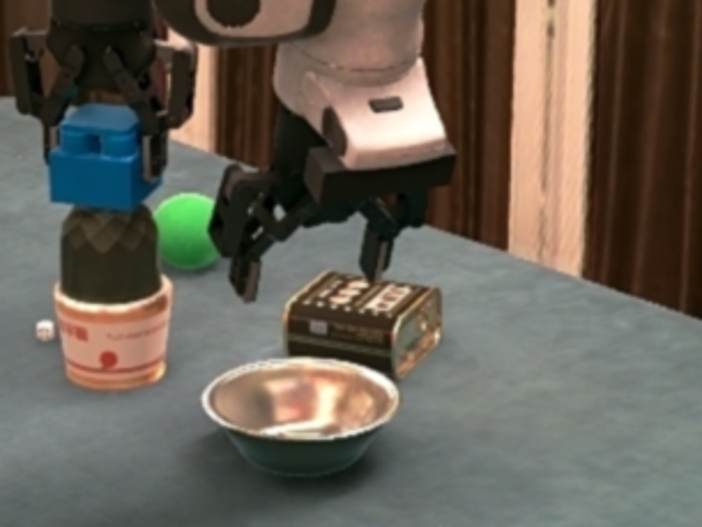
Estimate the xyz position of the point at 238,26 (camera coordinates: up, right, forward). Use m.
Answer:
(0.140, -0.067, 1.479)

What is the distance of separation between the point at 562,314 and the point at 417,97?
1.614 feet

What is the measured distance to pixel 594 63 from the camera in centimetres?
239.4

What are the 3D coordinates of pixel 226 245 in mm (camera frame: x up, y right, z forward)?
(12, -80, 1619)

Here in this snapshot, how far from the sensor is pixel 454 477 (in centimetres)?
171.7

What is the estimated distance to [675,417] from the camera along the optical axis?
1.811 m

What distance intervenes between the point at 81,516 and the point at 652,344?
50.8 cm

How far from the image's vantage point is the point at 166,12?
4.865 feet

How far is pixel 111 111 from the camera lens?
1821 mm

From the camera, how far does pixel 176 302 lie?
201.4cm

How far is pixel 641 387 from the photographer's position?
1.860 meters

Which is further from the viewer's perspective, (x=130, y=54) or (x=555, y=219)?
(x=555, y=219)

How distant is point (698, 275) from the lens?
8.023 feet

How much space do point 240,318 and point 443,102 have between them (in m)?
0.591

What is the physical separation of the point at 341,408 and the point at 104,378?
187mm
